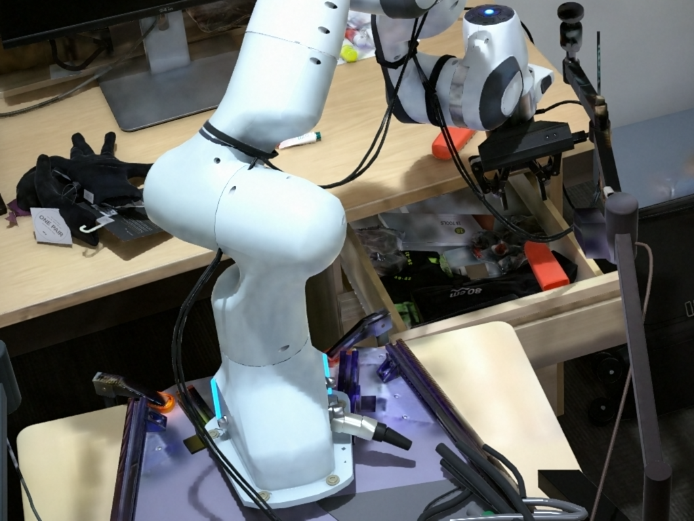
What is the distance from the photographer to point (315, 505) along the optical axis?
79.69 inches

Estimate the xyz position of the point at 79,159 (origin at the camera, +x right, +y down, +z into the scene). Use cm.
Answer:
(-41.4, -15.7, 256.2)

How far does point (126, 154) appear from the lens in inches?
104.62

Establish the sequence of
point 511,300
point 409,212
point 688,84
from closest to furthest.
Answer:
point 511,300 < point 409,212 < point 688,84

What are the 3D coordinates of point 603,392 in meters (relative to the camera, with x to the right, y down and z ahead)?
(0.500, 0.257, 3.223)

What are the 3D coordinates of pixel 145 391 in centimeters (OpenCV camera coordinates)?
(-26.6, 17.2, 218.1)

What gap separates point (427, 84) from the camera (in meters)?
2.27

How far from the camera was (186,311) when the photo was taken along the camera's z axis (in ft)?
6.13

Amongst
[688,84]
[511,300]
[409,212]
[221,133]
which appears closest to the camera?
[221,133]

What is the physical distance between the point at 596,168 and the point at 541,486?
5.722ft

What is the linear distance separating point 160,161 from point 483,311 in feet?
2.31

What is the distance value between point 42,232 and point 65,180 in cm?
12.2

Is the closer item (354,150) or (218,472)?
(218,472)

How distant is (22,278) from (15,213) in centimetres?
14.7

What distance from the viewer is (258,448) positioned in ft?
6.47

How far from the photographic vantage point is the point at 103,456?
2.14m

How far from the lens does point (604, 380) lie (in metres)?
3.02

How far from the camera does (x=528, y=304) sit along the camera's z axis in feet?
8.02

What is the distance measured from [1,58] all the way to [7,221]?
16.12 inches

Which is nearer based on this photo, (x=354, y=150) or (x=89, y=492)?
(x=89, y=492)

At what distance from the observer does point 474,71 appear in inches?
88.60

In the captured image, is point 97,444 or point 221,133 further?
point 97,444

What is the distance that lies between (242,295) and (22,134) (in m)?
0.96
